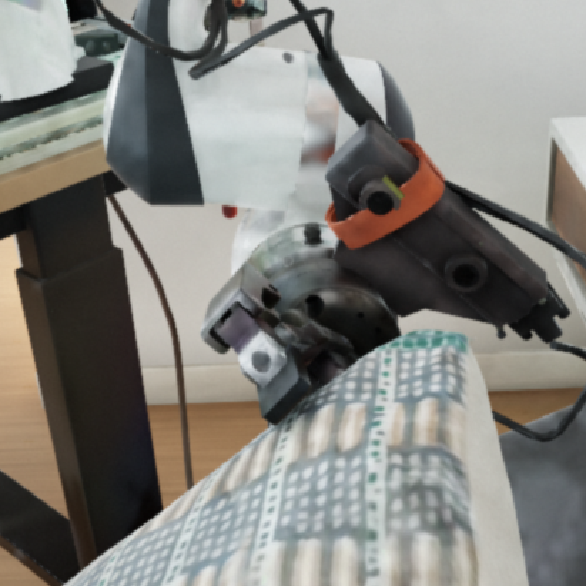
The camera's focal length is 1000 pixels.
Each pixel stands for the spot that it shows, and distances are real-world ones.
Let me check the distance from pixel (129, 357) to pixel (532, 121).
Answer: 86 centimetres
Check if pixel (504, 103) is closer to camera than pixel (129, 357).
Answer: no
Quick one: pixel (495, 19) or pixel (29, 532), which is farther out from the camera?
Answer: pixel (495, 19)
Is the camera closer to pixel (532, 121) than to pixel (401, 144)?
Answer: no
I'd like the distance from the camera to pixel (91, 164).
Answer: 92 centimetres
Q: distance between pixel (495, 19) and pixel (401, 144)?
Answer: 110 centimetres
